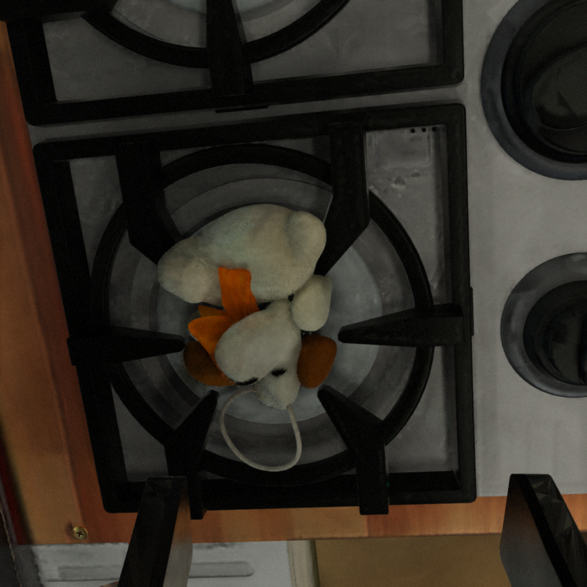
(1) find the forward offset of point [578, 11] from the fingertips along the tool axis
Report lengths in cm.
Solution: 9.7
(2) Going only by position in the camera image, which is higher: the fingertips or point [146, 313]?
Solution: Point [146, 313].
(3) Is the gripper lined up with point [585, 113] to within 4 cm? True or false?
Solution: False.
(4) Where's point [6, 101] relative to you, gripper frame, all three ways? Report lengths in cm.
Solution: 11.3 to the left; 5.7 up; 14.0 forward
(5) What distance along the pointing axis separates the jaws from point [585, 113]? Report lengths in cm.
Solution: 8.6
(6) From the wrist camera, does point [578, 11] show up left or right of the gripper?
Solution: right
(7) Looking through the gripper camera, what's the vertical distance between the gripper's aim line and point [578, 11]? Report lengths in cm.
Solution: 8.8 up
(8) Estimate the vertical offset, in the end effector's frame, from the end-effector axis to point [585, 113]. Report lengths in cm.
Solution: 6.2 up
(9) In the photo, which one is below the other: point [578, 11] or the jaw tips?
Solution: The jaw tips.
